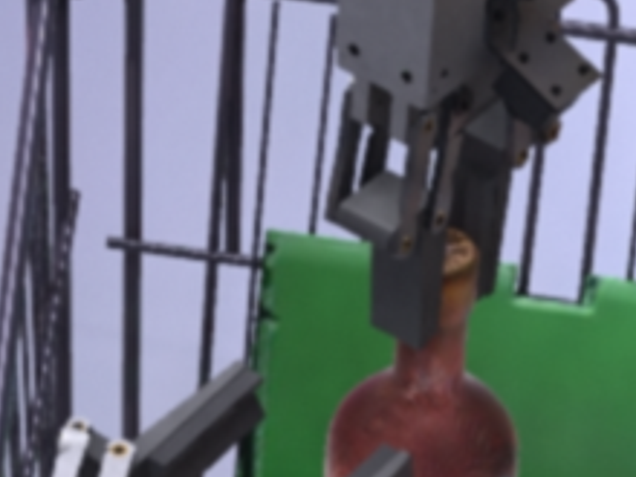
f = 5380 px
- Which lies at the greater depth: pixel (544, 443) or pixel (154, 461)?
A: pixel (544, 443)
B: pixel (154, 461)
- A
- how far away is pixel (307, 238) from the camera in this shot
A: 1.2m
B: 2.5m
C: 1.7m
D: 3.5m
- B
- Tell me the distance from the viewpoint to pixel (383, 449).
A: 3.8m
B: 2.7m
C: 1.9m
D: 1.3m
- C
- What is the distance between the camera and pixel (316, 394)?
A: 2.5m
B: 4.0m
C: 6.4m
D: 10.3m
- A
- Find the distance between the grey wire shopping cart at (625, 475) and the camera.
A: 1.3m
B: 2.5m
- B
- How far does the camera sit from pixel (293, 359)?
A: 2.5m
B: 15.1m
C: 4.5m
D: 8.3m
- A
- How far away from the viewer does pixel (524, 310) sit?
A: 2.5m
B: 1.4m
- A
